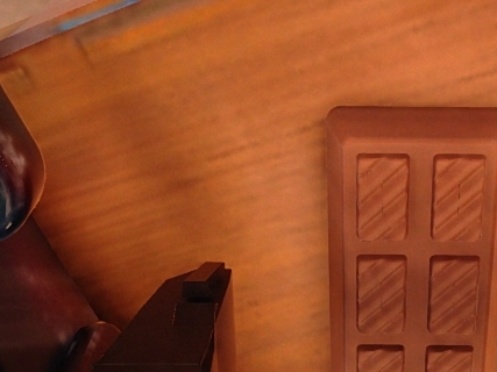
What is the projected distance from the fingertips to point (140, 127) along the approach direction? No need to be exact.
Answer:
About 2 centimeters.
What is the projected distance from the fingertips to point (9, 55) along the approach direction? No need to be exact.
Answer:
About 2 centimeters.
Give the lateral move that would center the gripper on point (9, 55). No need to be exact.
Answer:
Should be 7 centimeters left.
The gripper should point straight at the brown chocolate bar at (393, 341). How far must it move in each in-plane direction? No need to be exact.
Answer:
It needs 0 centimeters right and 1 centimeter down.
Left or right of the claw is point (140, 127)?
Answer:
For point (140, 127), it's left.
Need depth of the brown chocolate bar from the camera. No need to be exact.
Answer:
Roughly 19 centimeters from the viewpoint.
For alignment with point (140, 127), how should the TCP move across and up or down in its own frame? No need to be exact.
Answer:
It's 4 centimeters left and 3 centimeters up in the gripper's frame.
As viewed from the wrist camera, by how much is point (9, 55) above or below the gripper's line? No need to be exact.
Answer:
Jog 4 centimeters up.
